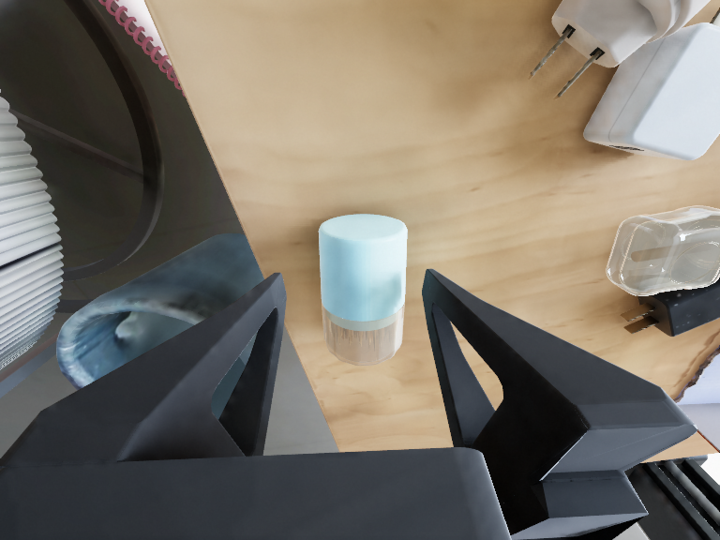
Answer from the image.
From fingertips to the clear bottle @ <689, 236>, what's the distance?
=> 155 millimetres
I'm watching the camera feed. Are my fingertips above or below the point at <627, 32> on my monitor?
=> Below
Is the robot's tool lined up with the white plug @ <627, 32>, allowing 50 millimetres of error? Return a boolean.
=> False
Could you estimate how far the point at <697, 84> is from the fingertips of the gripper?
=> 143 millimetres
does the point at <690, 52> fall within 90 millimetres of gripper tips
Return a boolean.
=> False
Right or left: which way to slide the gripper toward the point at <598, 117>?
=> Right
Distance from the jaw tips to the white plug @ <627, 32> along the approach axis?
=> 22 millimetres
